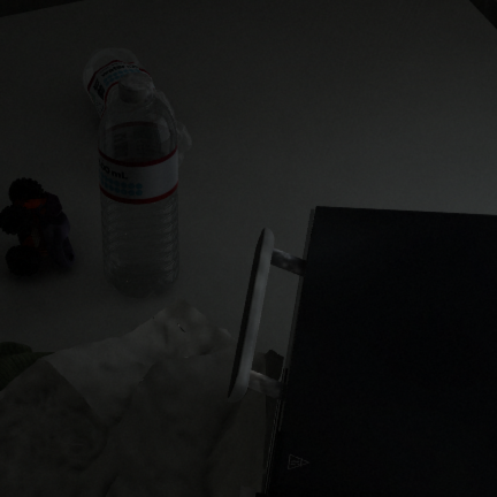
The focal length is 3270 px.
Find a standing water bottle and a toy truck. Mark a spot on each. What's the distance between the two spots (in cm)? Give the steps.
Standing water bottle: pixel (131, 140), depth ≈ 261.0 cm
Toy truck: pixel (35, 206), depth ≈ 270.5 cm
Offset in the image plane ≈ 10.3 cm
Depth offset = 270.5 - 261.0 = 9.5 cm
Straight-line distance = sqrt(offset in the image plane^2 + depth offset^2) = sqrt(10.3^2 + 9.5^2) = 14.0 cm
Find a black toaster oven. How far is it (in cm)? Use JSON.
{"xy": [375, 361], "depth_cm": 228.3}
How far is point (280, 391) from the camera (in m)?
2.273
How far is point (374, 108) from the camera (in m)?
2.964
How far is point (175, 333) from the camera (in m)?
2.557
